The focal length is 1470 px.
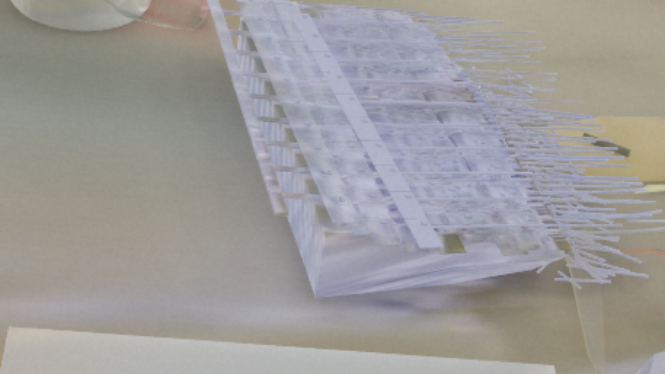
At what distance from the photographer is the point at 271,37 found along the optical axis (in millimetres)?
1392

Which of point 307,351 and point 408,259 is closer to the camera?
point 307,351

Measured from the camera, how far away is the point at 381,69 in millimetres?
1382

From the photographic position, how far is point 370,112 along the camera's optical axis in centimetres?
131.1

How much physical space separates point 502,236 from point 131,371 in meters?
0.406

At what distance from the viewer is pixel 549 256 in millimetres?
1218

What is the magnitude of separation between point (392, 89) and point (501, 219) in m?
0.206

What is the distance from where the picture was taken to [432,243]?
1150 mm

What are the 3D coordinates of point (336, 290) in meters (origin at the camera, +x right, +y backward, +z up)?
(0.004, -1.196, -0.084)

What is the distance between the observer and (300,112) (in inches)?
50.72

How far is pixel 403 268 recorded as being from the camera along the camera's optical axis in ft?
3.938

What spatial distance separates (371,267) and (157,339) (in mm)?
314

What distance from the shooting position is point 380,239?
3.767ft

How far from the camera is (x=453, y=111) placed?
4.389ft

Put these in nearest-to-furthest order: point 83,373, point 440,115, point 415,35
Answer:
1. point 83,373
2. point 440,115
3. point 415,35

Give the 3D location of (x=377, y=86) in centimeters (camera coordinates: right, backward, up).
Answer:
(4.2, -135.4, 9.3)

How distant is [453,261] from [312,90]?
0.222m

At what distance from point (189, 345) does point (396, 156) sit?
1.293 ft

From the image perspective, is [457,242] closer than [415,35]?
Yes

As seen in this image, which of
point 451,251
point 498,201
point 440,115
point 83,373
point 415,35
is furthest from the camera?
point 415,35

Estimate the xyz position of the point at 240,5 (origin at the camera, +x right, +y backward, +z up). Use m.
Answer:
(-0.090, -1.443, 0.178)

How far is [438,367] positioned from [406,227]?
0.263 m

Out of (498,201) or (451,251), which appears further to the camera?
(498,201)
